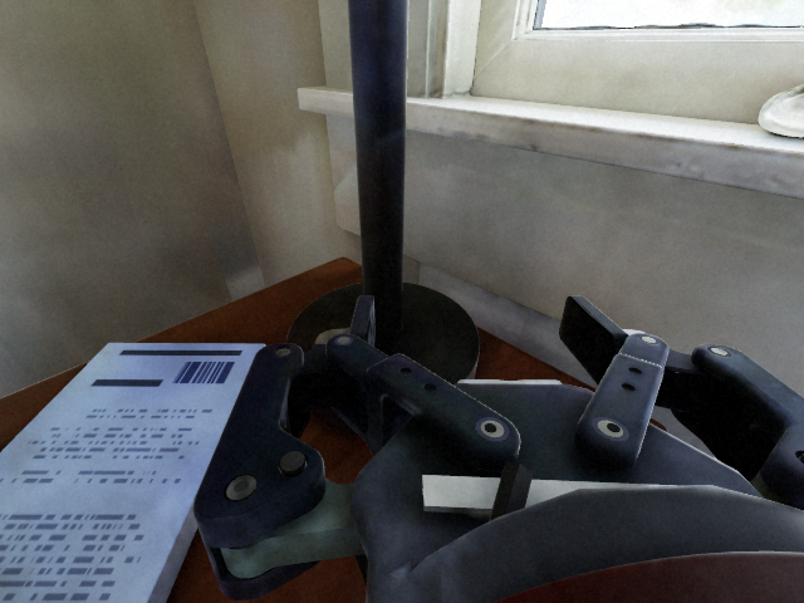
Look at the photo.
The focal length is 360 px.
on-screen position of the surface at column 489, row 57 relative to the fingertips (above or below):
above
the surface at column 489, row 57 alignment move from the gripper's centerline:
right 5.1 centimetres / up 14.1 centimetres
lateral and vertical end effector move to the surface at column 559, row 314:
right 11.3 centimetres / down 7.1 centimetres
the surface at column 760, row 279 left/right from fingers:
right 19.1 centimetres
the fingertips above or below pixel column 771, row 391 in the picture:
above
